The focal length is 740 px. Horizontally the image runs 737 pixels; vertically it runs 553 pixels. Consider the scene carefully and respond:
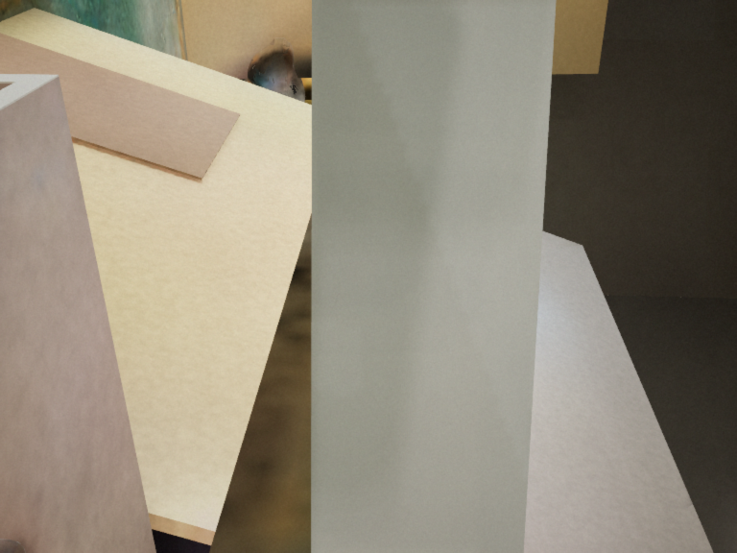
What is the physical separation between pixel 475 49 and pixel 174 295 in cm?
93.4

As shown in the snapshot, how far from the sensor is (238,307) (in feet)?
3.200

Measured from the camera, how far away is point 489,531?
62 mm

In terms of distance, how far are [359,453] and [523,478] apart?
1.4 centimetres

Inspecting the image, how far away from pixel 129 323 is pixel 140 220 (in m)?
0.239

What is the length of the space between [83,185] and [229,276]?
0.275m

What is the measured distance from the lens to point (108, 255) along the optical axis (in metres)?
0.973

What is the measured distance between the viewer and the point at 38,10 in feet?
5.381

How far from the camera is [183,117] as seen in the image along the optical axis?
4.574ft

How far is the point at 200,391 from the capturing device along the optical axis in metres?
0.824

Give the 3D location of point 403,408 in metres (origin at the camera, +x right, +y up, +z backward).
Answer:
(0.003, -0.011, -0.060)

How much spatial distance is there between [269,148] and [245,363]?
649 mm

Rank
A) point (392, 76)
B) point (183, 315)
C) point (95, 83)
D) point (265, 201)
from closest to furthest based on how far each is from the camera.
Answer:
point (392, 76) < point (183, 315) < point (265, 201) < point (95, 83)

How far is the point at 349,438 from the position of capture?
6.1 cm

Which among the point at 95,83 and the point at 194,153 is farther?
the point at 95,83

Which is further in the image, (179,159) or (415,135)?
(179,159)

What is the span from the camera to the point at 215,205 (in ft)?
3.855

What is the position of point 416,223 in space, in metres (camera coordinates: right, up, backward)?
(0.004, 0.004, -0.057)

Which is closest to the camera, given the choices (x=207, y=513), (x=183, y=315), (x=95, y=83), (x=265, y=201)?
(x=207, y=513)

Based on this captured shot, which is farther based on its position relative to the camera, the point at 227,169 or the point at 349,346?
the point at 227,169

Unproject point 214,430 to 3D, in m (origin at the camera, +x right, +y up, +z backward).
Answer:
(-0.164, -0.164, -0.782)

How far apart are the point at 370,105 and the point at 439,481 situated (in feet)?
0.102

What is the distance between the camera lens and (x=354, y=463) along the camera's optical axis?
61 mm
